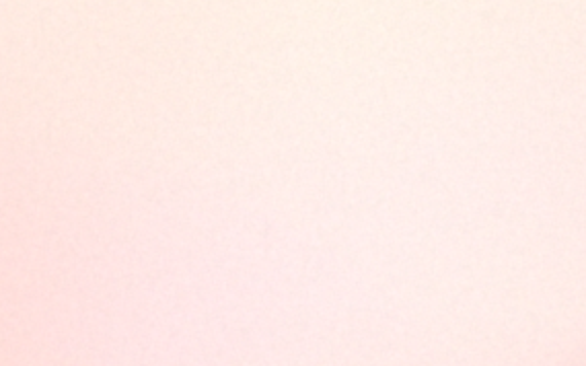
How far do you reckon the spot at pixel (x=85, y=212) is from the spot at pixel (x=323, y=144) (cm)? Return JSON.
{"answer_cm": 2.3}

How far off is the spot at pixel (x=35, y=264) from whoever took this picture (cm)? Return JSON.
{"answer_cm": 12.9}

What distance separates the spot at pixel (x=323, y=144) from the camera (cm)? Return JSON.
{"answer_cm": 13.7}

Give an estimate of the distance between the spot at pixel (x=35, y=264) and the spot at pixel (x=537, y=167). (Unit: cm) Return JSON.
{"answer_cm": 4.7}

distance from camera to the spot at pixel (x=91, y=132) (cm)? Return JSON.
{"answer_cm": 13.7}

